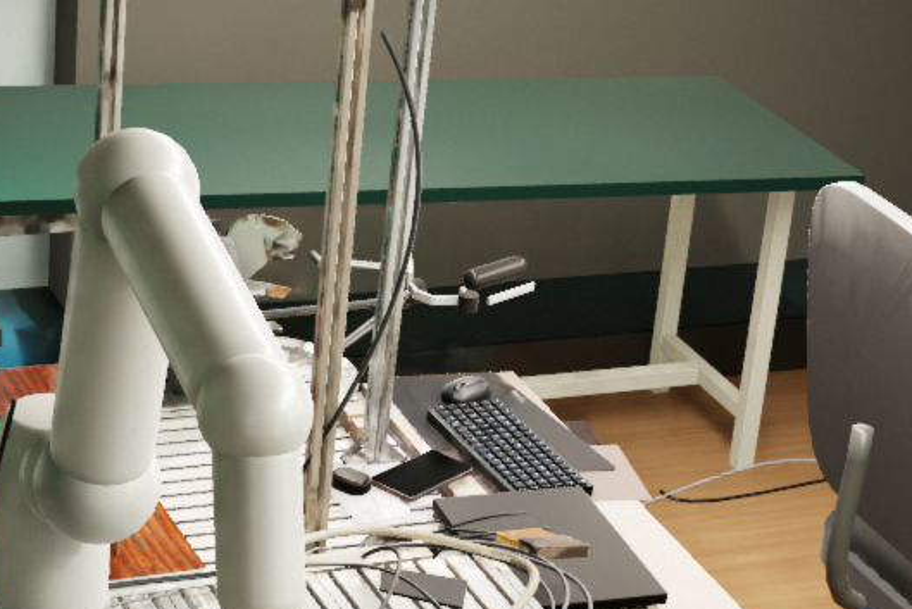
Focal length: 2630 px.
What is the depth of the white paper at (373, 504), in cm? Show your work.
Real span ≈ 9.0 cm
Edges: (341, 504), (404, 504)
Span in the image = 404 − 341 = 63 px
Depth = focal length × real span / span in the image = 2630 × 9.0 / 63 = 375.7 cm
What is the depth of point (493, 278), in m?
4.18
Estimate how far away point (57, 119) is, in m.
5.05
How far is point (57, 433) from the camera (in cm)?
273.6
